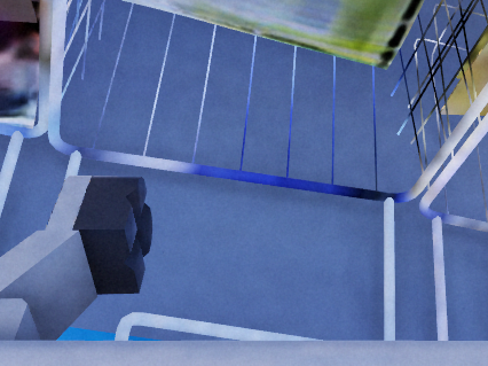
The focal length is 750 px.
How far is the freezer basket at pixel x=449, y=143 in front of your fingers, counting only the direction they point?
16 centimeters
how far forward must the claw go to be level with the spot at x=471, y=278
16 centimeters
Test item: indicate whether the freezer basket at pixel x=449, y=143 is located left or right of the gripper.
right
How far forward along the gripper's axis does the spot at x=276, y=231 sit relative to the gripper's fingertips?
16 centimeters
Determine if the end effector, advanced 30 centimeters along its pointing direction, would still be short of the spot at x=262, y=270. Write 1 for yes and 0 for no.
0
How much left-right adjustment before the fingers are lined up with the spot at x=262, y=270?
3 centimeters left
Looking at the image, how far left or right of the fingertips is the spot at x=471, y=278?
8 centimeters right
